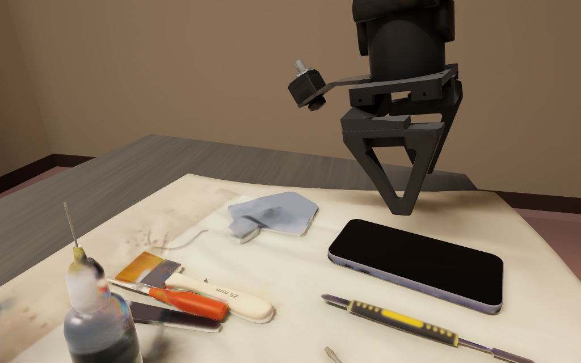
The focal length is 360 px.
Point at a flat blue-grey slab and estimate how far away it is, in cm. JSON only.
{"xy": [255, 215], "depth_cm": 42.1}
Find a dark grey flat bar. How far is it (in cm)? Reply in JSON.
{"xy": [141, 311], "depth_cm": 28.6}
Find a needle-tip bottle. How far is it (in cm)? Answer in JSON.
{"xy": [91, 323], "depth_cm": 19.2}
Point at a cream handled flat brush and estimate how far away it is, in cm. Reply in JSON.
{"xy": [154, 269], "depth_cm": 32.9}
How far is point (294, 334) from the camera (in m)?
0.271
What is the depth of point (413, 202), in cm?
26.8
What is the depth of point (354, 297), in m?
0.307
